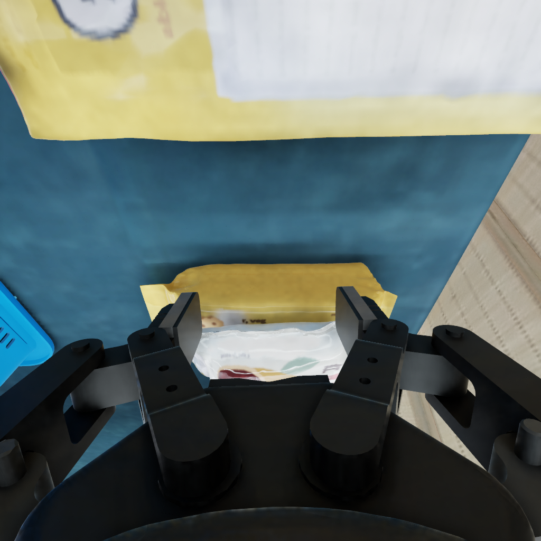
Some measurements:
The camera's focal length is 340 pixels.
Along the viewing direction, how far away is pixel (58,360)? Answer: Approximately 9.8 centimetres
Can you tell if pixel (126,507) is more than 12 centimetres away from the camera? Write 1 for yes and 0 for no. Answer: 0
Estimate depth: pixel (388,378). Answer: Approximately 7.6 centimetres
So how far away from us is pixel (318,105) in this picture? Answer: Approximately 8.5 centimetres
